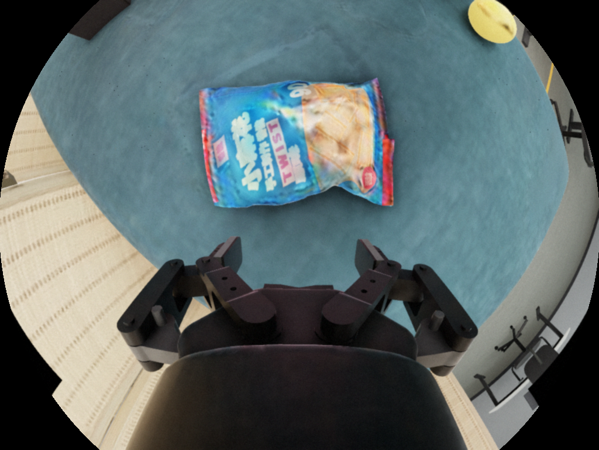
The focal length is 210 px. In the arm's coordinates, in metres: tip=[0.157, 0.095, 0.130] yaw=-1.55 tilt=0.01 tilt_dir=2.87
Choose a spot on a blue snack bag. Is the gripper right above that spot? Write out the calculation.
Blue snack bag: pixel (249, 167)
Where the gripper would land: (299, 223)
Gap right in the image ~ -0.041 m
Gap up in the image ~ 0.058 m
Image right, in the arm's axes = (cos(yaw), sin(yaw)) = (cos(-1.55), sin(-1.55)) = (0.021, -1.000)
Image up, in the arm's axes = (-sin(yaw), cos(yaw)) = (1.000, 0.021)
Move = gap right * image right + gap up * image up = -0.041 * (0.021, -1.000) + 0.058 * (1.000, 0.021) = (0.057, 0.042) m
Target = tip + move = (0.157, 0.095) + (0.057, 0.042) = (0.214, 0.137) m
Distance to move = sqrt(0.057**2 + 0.042**2) = 0.071 m
Lined up (within 0.02 m)? 0.071 >= 0.02, so no
